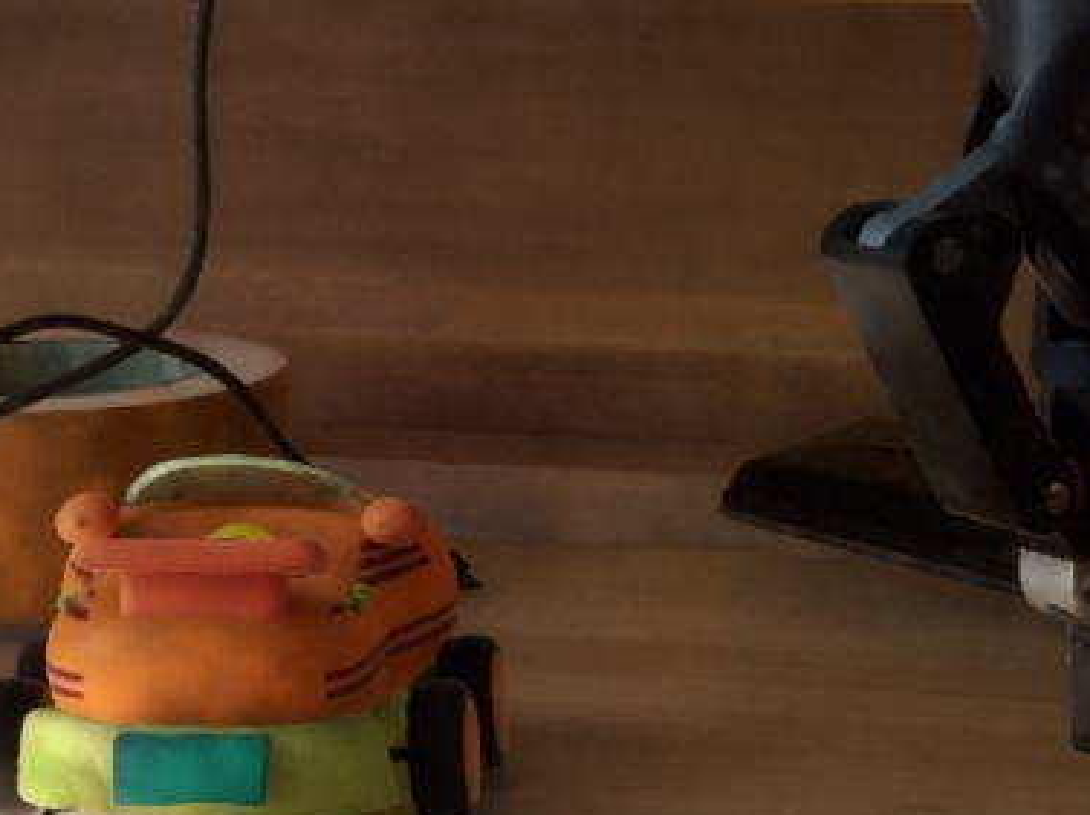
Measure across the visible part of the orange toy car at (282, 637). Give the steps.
Actual size ≈ 9.5 cm
Edges: (29, 636), (494, 639)
Apparent size = √((494 − 29)² + (639 − 636)²) = 465 px
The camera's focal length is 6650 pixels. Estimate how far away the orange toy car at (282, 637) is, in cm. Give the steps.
Distance = focal length × actual size / apparent size = 6650 × 9.5 / 465 = 135.9 cm
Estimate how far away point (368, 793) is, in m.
1.273
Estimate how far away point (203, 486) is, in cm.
133.3
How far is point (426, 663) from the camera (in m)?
1.329
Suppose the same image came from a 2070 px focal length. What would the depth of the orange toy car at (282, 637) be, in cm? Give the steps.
Distance = focal length × actual size / apparent size = 2070 × 9.5 / 465 = 42.3 cm
